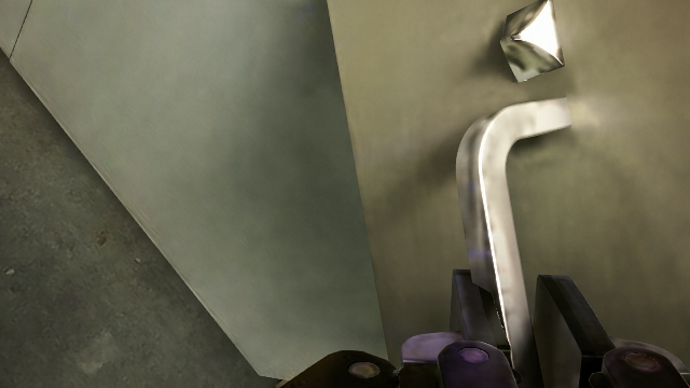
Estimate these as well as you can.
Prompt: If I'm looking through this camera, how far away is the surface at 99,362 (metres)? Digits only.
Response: 1.166

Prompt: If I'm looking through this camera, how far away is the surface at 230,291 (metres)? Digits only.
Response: 1.015

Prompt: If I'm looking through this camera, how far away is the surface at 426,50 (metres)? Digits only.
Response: 0.212

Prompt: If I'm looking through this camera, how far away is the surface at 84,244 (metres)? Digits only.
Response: 1.179

